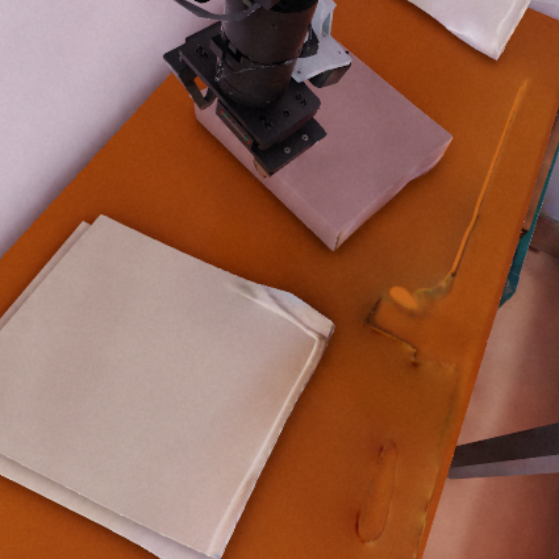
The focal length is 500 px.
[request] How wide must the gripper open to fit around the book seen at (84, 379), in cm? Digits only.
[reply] 26.1
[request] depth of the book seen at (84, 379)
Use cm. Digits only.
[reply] 43.6
